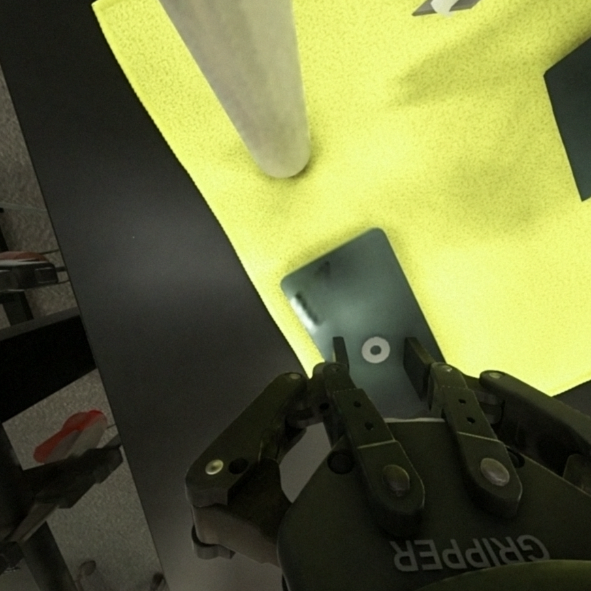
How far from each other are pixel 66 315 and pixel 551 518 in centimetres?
53.8

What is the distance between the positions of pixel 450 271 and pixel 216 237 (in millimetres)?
164

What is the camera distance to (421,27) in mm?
139

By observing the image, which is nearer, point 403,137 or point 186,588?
point 403,137

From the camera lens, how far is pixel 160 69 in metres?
0.172

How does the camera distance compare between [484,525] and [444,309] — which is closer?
[484,525]

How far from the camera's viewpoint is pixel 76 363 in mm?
417

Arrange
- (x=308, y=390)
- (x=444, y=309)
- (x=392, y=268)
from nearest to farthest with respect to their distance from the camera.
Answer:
(x=308, y=390), (x=392, y=268), (x=444, y=309)

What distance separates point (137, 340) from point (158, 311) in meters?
0.032

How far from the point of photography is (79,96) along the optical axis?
7.35 inches

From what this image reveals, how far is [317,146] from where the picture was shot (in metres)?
0.165

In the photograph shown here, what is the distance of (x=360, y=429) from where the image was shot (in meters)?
0.074

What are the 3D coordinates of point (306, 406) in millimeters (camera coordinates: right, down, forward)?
(7, 48, 112)

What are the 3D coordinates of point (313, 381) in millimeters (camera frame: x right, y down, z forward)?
(11, 40, 122)

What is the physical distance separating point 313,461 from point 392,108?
271 mm

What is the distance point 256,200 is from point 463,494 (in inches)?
6.97

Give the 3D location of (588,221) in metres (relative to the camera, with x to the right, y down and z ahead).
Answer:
(0.191, -0.048, 0.145)

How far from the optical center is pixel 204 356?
220 millimetres

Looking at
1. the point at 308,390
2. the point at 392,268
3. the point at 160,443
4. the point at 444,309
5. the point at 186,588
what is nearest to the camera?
the point at 308,390

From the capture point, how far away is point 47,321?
0.406 m

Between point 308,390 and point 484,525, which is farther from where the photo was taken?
point 308,390

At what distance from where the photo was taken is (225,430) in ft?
0.289

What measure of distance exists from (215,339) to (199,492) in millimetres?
150
